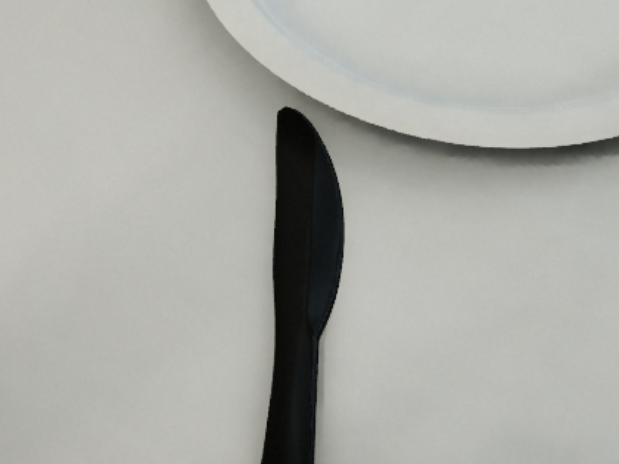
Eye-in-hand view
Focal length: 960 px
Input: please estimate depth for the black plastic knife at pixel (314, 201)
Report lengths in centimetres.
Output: 22.1 centimeters
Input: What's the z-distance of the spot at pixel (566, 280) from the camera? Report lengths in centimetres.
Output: 21.4 centimeters
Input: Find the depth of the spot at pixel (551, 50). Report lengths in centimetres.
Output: 25.4 centimeters
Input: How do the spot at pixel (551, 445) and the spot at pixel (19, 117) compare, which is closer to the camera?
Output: The spot at pixel (551, 445)
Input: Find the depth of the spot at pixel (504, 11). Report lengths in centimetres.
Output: 26.3 centimeters
